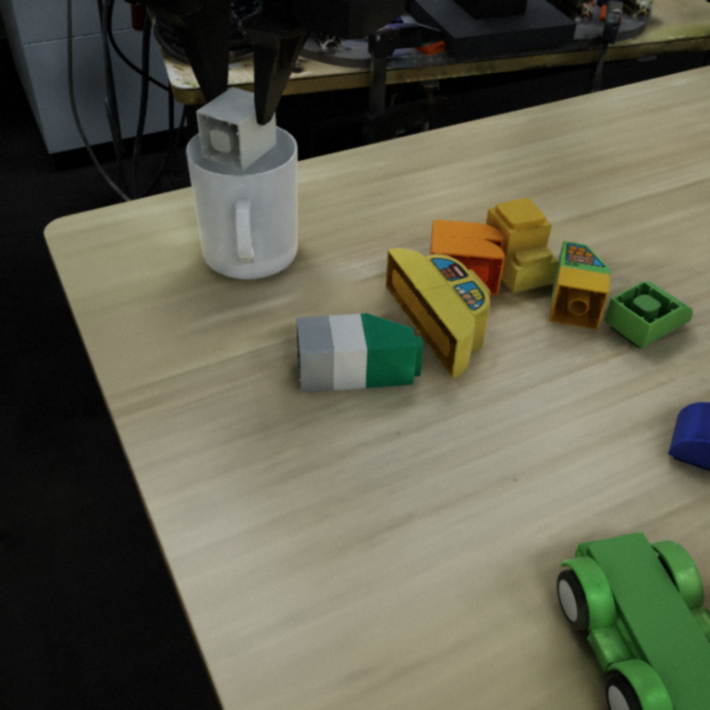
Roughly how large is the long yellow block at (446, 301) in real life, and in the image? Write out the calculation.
True size ≈ 8.2 cm
Edges: (408, 248), (481, 348)
Apparent size = √((481 - 408)² + (348 - 248)²) = 124 px
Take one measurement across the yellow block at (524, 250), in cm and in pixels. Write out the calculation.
True size ≈ 6.2 cm
Edges: (513, 200), (533, 288)
Apparent size = √((533 - 513)² + (288 - 200)²) = 90 px
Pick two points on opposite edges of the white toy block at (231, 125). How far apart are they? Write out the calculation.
True size ≈ 4.4 cm
Edges: (211, 100), (257, 158)
Apparent size = √((257 - 211)² + (158 - 100)²) = 74 px
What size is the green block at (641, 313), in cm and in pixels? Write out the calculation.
True size ≈ 4.3 cm
Edges: (613, 330), (673, 296)
Apparent size = √((673 - 613)² + (330 - 296)²) = 69 px
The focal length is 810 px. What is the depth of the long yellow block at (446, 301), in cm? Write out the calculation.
Distance from the camera = focal length · true size / apparent size = 810 · 8.2 / 124 = 53.6 cm
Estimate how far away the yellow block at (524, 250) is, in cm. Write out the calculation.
Distance from the camera = focal length · true size / apparent size = 810 · 6.2 / 90 = 55.8 cm
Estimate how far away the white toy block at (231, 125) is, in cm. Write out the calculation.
Distance from the camera = focal length · true size / apparent size = 810 · 4.4 / 74 = 48.2 cm
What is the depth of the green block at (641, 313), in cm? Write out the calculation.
Distance from the camera = focal length · true size / apparent size = 810 · 4.3 / 69 = 50.5 cm
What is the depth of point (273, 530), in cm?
41.1
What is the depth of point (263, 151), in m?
0.518
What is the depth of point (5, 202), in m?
2.101
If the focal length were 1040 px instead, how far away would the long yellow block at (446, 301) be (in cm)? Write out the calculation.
Distance from the camera = focal length · true size / apparent size = 1040 · 8.2 / 124 = 68.8 cm
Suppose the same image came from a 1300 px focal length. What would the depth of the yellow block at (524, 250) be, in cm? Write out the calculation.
Distance from the camera = focal length · true size / apparent size = 1300 · 6.2 / 90 = 89.6 cm
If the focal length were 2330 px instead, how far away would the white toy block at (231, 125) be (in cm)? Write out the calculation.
Distance from the camera = focal length · true size / apparent size = 2330 · 4.4 / 74 = 138.5 cm
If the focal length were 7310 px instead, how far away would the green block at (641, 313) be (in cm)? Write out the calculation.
Distance from the camera = focal length · true size / apparent size = 7310 · 4.3 / 69 = 455.6 cm
